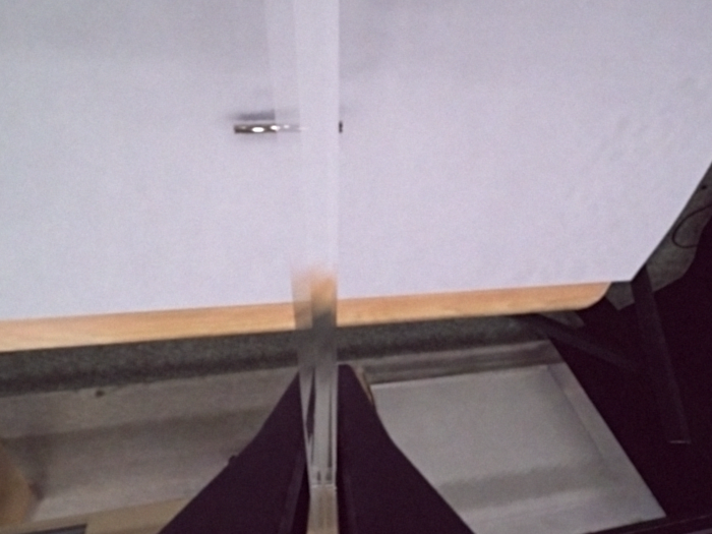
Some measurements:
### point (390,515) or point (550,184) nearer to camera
point (390,515)

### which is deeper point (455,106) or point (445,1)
point (455,106)

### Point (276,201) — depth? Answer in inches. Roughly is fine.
13 inches

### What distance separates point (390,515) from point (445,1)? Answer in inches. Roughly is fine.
12 inches

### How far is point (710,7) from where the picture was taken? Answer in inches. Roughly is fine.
12 inches

